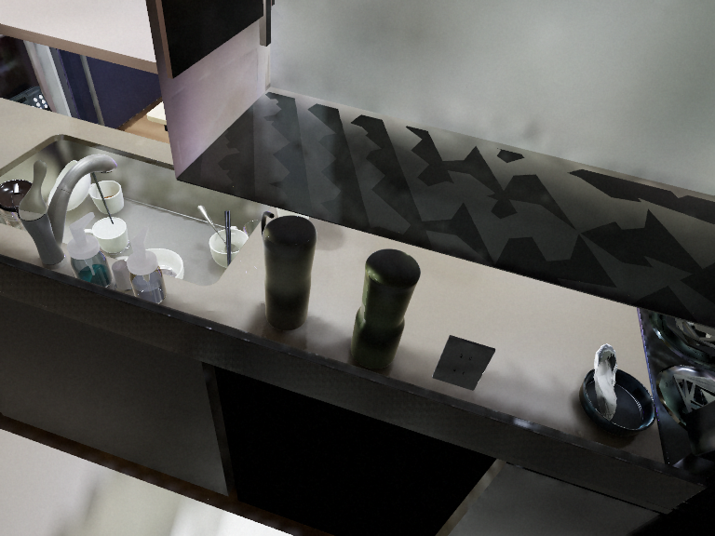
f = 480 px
**What is the distance between the tap spout at x=57, y=220 and the dark green container at x=376, y=314, measured point to point? Reply in plain English.**
I get 0.731m.

**What is the distance between the round black container at x=620, y=395 and the white mug at x=116, y=245, measured point to point? Reply in plain English.**
I get 1.338m.

**What is the distance between the point at x=460, y=523 and the point at x=595, y=338, measured point to point? Reply in plain English.**
I get 0.555m.

**What is the distance between the point at x=50, y=291 and the point at x=480, y=523, measured point to point? Reply in plain English.**
I get 1.083m.

